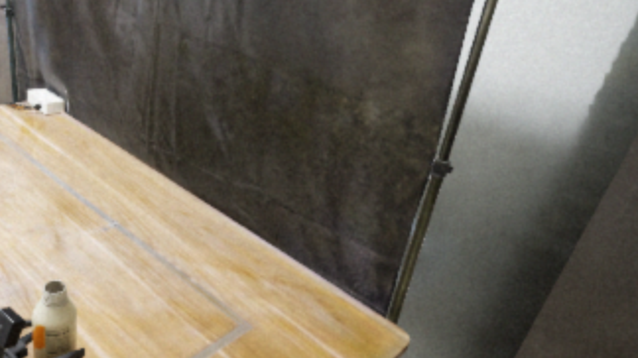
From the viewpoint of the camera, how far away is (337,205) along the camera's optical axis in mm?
1184

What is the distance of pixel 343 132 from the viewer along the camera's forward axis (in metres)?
1.129

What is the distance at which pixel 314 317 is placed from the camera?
1083mm

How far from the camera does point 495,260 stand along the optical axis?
177.7 cm

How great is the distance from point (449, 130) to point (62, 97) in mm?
1324

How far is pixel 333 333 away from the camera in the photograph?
3.473 feet

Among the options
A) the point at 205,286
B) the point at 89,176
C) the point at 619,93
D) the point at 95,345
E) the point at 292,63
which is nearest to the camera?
the point at 95,345

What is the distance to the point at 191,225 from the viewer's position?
1.262 metres

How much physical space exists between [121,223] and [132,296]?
0.262 meters

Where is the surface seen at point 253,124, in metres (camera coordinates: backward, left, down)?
(-1.250, 0.163, -0.131)

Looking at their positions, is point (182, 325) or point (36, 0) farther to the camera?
point (36, 0)

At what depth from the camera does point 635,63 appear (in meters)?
1.461

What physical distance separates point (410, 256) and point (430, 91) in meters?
0.329

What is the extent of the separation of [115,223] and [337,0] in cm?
70.0

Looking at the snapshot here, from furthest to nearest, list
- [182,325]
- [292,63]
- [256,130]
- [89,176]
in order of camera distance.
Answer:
1. [89,176]
2. [256,130]
3. [292,63]
4. [182,325]

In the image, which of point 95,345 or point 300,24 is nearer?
point 95,345

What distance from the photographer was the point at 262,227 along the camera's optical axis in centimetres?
131.9

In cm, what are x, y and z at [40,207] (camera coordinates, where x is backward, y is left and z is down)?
(-116.3, 67.9, 7.2)

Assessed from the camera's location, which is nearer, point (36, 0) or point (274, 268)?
point (274, 268)

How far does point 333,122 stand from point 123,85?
70.3 cm

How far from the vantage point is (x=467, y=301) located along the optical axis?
1.864m

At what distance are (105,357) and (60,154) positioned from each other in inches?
31.10

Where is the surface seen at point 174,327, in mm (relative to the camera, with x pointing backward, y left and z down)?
(-950, 273, 280)
